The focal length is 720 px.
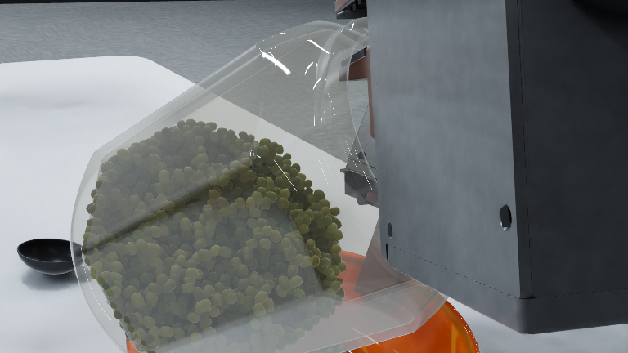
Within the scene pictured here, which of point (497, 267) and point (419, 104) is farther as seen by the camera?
point (419, 104)

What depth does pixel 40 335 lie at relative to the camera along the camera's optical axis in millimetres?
486

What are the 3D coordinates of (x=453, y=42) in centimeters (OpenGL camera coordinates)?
(2.6, 2.5, -13.5)

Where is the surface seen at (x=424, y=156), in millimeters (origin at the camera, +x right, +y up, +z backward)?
(24, 4, -155)

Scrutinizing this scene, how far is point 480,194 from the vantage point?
5.02 inches

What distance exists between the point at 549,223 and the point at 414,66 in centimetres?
5.6

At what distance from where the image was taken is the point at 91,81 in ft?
3.412

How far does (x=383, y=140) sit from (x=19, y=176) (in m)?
0.615

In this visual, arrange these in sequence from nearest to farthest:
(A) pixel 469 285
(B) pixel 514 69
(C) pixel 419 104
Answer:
(B) pixel 514 69
(A) pixel 469 285
(C) pixel 419 104

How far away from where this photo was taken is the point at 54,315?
50.9 cm

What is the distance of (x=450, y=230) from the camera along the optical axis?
14.3 cm

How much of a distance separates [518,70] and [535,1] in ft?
0.038

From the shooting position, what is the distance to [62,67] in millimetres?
1090

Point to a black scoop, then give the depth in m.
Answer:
[60, 258], 0.570 m

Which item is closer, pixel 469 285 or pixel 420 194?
pixel 469 285

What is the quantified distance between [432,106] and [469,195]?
25 millimetres

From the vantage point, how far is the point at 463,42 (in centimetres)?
13.1

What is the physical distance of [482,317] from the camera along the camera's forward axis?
56.7cm
